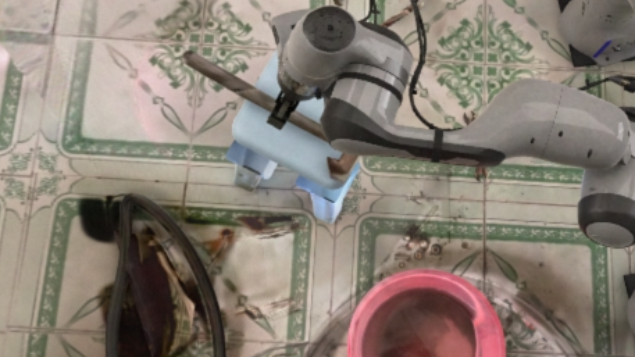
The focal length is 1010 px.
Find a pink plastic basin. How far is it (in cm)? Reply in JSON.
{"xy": [414, 327], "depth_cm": 186.3}
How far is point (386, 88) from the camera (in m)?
1.397
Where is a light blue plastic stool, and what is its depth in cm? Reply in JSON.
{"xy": [279, 145], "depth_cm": 179.4}
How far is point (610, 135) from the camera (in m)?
1.372
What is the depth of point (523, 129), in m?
1.376
